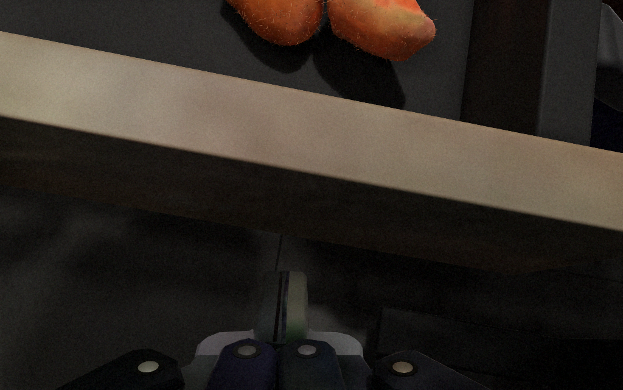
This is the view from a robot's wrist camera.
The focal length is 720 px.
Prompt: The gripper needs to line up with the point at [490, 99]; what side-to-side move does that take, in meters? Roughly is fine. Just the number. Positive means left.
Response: -0.06

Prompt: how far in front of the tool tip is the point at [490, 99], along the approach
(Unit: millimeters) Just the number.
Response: 54

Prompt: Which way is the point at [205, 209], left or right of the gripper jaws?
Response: left

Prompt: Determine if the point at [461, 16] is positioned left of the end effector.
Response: No.

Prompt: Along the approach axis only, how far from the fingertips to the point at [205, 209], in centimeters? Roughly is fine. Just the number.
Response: 5

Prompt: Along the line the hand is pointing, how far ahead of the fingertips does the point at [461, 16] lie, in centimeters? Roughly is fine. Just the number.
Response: 10

